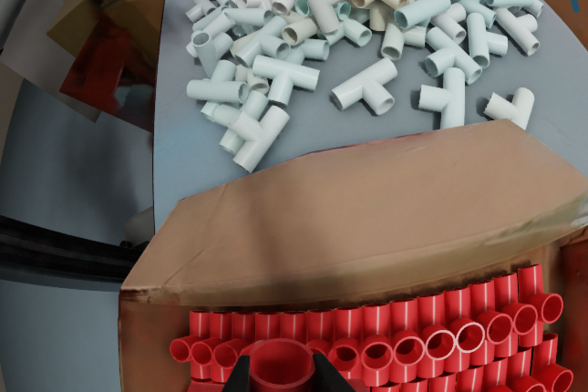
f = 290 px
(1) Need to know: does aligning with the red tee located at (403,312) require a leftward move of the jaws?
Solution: no
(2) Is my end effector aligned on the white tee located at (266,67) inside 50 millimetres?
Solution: no
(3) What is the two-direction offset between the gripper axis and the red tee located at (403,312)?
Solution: right 10.3 centimetres, then down 6.2 centimetres
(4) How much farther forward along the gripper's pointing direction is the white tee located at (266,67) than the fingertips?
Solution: about 24.9 centimetres
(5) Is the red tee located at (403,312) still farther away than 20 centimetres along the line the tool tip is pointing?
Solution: no
